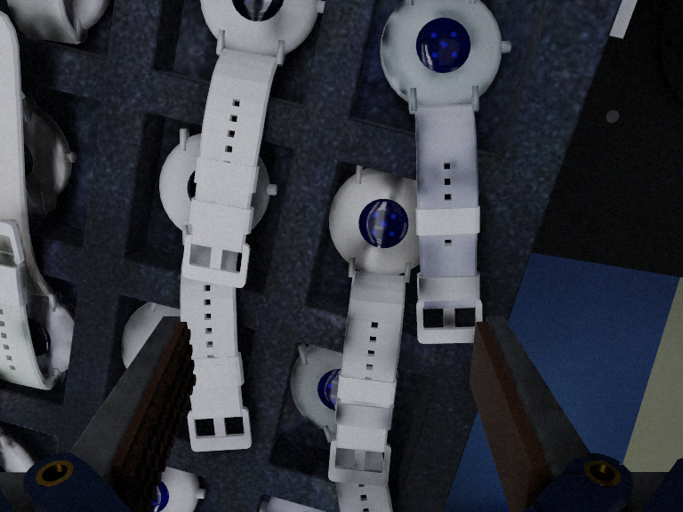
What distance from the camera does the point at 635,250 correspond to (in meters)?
0.623

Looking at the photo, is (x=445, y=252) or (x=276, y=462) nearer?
(x=445, y=252)

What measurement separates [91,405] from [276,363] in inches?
3.40

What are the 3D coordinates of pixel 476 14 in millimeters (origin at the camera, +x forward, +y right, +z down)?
(225, 49, -89)

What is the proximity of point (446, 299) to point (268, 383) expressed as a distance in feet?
0.273

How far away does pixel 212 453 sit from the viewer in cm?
26.9

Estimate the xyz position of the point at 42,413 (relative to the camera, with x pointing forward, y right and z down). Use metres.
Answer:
(0.273, -0.133, 0.070)

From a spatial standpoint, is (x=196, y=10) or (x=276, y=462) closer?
(x=196, y=10)

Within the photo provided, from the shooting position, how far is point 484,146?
0.810 ft

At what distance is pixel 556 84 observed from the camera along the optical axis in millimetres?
217

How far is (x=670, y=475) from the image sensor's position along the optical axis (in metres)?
0.105

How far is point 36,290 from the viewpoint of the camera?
0.850 ft

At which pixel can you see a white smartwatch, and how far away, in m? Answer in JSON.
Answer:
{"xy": [419, 56], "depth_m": 0.225}

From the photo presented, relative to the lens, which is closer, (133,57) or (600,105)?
(133,57)

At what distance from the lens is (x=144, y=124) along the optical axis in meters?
0.236

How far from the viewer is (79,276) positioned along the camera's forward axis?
254mm

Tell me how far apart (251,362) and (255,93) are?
0.355ft

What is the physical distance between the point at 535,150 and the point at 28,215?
0.204 metres
